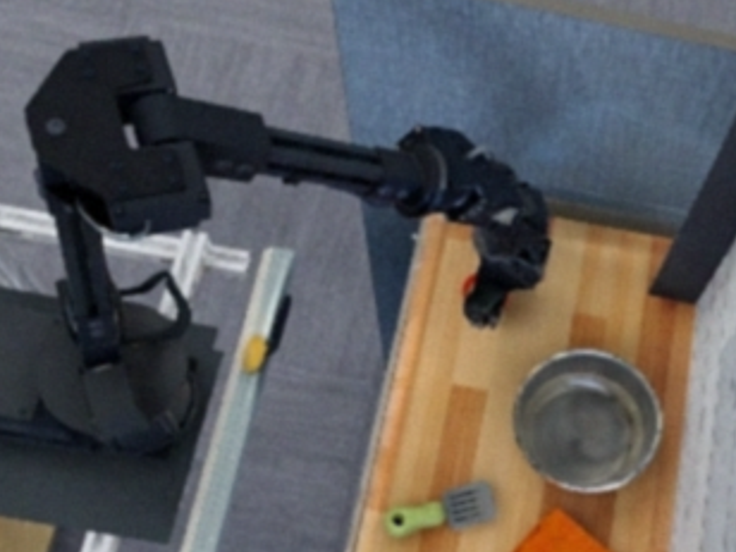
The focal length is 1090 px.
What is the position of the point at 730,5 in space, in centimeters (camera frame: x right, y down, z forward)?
(61.3, -46.2, 181.3)

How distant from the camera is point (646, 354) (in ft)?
3.04

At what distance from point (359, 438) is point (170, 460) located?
64.7 cm

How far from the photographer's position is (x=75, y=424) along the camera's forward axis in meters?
0.83

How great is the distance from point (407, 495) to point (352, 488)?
624 millimetres

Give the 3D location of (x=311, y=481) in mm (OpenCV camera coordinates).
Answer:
(-73, 279, 1507)

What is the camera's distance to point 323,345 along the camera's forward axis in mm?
1588

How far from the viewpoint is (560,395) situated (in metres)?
0.92

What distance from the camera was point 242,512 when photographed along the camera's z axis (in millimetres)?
1495

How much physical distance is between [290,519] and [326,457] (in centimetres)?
9.5

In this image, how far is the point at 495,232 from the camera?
0.77 m

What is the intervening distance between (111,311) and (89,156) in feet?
0.63

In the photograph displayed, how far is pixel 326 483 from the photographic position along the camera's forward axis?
4.936 feet

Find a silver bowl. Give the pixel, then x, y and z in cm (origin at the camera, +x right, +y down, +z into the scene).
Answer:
(610, 443), at (20.3, 14.1, 89.5)

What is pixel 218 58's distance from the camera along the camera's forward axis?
179.4 cm
